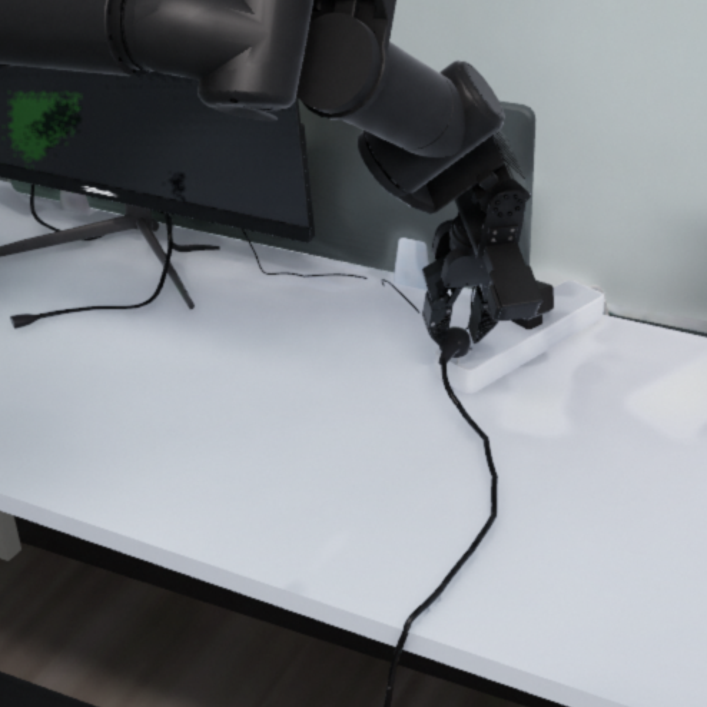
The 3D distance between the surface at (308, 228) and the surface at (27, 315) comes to 0.38 metres.
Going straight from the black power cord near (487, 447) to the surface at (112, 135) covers 0.66 metres.
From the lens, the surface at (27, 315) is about 1.68 metres away.
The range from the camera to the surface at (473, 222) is 1.35 metres.
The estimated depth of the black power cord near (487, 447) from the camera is 1.38 metres.
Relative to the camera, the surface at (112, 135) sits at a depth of 1.69 metres.
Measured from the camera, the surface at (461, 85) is 1.20 metres away.
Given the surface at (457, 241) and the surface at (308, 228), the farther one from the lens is the surface at (308, 228).
